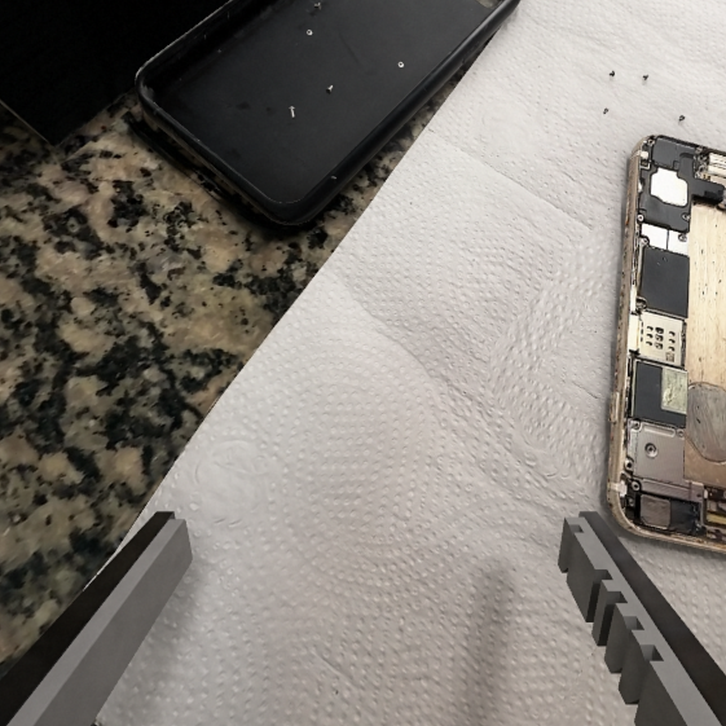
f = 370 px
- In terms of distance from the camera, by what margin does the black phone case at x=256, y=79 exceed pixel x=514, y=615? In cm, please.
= 2.1
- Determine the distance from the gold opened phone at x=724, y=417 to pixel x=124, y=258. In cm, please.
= 19.7
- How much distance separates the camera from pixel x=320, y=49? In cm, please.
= 12.8
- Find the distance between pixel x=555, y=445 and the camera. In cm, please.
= 11.1
